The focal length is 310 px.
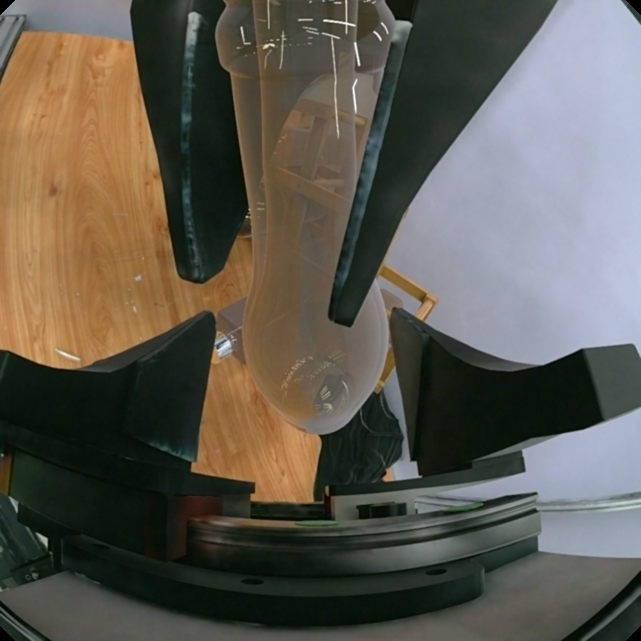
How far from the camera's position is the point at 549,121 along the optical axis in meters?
0.38

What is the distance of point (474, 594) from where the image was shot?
0.062 ft

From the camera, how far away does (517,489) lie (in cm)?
55.5

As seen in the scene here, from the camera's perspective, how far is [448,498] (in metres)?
0.67

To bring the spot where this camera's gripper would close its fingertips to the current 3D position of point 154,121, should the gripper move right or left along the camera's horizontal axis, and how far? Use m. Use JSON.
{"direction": "left", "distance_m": 0.025}

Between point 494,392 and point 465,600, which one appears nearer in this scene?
point 465,600

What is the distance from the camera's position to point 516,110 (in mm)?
415

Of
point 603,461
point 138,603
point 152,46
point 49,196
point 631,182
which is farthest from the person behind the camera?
point 603,461

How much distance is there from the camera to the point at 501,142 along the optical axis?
18.00 inches

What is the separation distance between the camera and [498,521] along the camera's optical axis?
0.094ft

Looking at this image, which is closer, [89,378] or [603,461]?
[89,378]

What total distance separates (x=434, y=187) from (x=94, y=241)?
61.6cm

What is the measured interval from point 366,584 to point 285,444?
513mm

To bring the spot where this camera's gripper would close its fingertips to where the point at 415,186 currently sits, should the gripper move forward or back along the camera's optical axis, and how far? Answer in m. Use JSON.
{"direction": "back", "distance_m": 0.100}

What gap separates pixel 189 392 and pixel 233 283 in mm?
373

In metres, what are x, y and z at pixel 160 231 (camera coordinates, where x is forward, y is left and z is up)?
(0.378, 0.226, 0.125)

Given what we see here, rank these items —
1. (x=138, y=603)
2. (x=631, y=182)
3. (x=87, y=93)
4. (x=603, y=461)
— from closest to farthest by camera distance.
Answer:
(x=138, y=603) → (x=87, y=93) → (x=631, y=182) → (x=603, y=461)

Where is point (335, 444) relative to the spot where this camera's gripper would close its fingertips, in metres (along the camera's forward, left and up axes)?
(0.442, -0.039, -0.258)

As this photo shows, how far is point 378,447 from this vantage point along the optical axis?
0.67m

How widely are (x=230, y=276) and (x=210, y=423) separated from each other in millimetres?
226

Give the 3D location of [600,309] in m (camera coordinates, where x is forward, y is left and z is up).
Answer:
(0.405, -0.530, 0.021)

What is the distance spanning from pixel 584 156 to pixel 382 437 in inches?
29.77

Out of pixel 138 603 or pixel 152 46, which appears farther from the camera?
pixel 152 46

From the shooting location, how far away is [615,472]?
392 millimetres

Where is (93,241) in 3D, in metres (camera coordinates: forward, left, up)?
(0.302, 0.286, 0.100)

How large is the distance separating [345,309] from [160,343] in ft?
0.24

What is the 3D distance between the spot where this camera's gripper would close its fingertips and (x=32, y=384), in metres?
0.11
